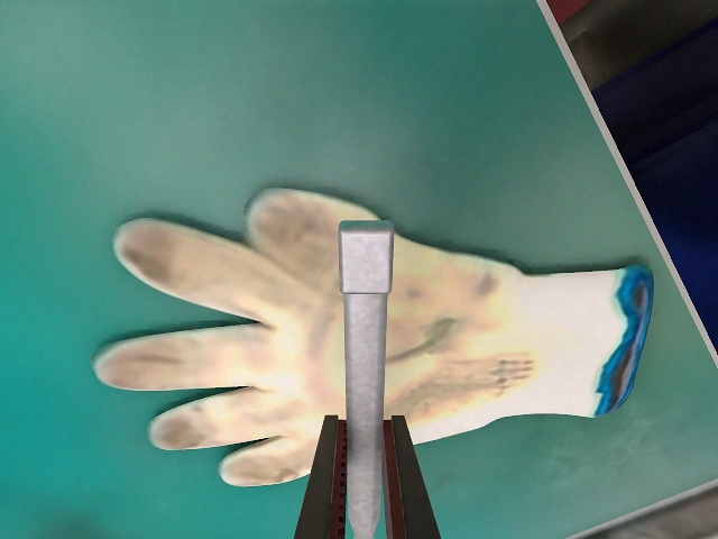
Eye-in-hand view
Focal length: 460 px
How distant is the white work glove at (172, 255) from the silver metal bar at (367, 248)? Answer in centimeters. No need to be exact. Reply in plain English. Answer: The distance of the silver metal bar at (367, 248) from the white work glove at (172, 255) is about 8 centimeters.
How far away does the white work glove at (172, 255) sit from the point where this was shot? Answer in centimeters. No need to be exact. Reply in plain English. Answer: The white work glove at (172, 255) sits 17 centimeters from the camera.
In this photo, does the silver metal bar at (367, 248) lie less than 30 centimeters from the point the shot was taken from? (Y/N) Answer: Y
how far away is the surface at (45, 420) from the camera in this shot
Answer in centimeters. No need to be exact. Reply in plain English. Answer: Relative to the camera, the surface at (45, 420) sits at a depth of 22 centimeters.
